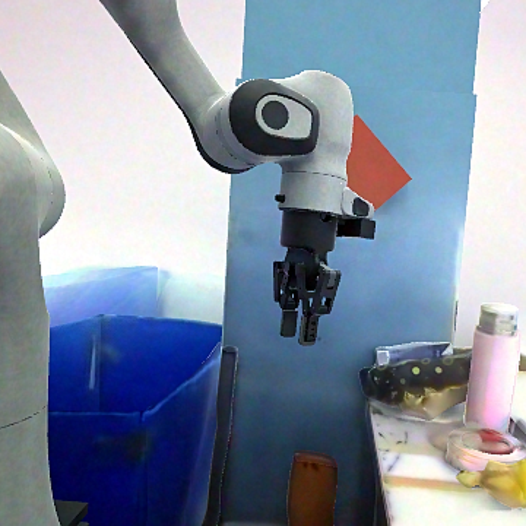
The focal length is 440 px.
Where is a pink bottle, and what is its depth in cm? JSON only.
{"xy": [498, 354], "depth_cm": 72.2}
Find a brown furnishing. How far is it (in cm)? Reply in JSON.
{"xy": [320, 491], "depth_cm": 65.5}
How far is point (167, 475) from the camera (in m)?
0.817
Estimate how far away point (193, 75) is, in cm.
56.9
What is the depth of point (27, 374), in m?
0.372
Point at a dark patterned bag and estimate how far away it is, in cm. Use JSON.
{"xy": [418, 383], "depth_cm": 76.6}
